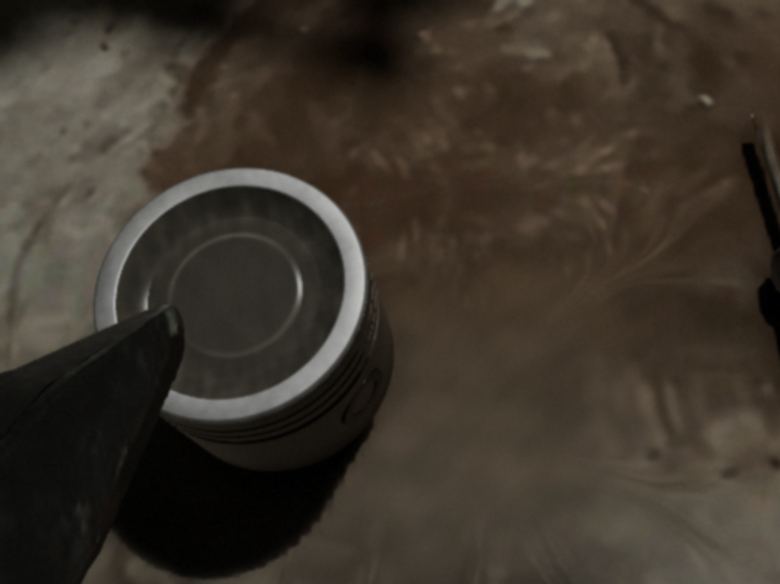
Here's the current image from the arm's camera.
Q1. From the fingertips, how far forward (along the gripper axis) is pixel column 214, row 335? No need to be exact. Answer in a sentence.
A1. The approach depth from the fingertips to pixel column 214, row 335 is about 2 inches.

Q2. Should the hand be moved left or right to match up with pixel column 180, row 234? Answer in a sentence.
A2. To center on pixel column 180, row 234, the arm must translate left.

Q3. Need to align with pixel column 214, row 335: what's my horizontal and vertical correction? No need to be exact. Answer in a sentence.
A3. Aiming the tool tip at pixel column 214, row 335 without moving forward requires 3 inches left and 2 inches down.

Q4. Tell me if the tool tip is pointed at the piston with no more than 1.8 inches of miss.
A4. No

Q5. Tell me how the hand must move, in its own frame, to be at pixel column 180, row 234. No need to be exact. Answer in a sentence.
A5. The hand-frame displacement from the fingertips to pixel column 180, row 234 is 3 inches left, 1 inch down and 3 inches forward.

